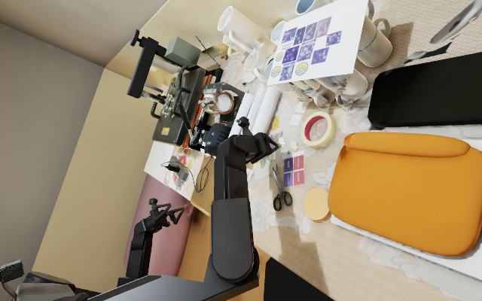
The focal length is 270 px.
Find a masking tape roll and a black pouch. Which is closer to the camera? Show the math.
Masking tape roll: pixel (330, 129), depth ≈ 74.6 cm
Black pouch: pixel (414, 92), depth ≈ 58.8 cm
Depths: 58.8 < 74.6
Answer: black pouch
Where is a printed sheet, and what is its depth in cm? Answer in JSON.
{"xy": [317, 39], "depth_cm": 67.6}
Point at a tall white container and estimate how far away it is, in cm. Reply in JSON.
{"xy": [249, 33], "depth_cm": 103.3}
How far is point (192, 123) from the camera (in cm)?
132.4
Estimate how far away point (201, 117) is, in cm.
115.3
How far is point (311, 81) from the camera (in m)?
0.693
